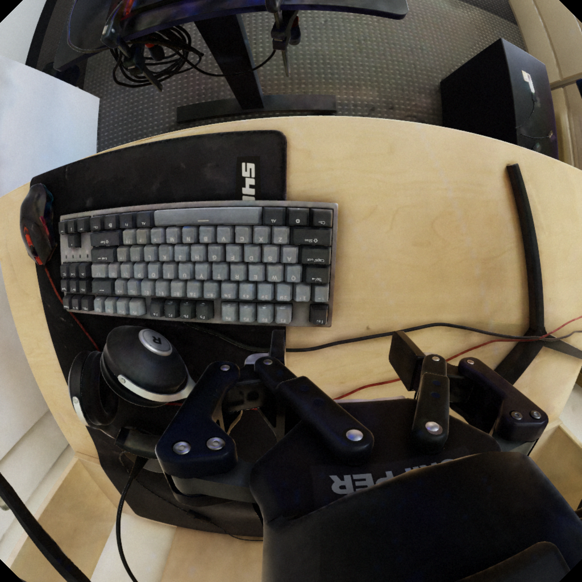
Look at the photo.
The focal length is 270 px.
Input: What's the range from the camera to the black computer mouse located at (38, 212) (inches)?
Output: Roughly 9.9 in.
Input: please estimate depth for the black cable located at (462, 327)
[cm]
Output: It's 32.2 cm away.
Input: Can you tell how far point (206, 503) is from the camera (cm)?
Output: Approximately 6.7 cm.
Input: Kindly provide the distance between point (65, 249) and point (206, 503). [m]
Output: About 0.364 m apart.
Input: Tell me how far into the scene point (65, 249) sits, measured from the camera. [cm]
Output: Point (65, 249) sits about 27.3 cm away.
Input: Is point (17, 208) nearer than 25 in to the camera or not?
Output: Yes
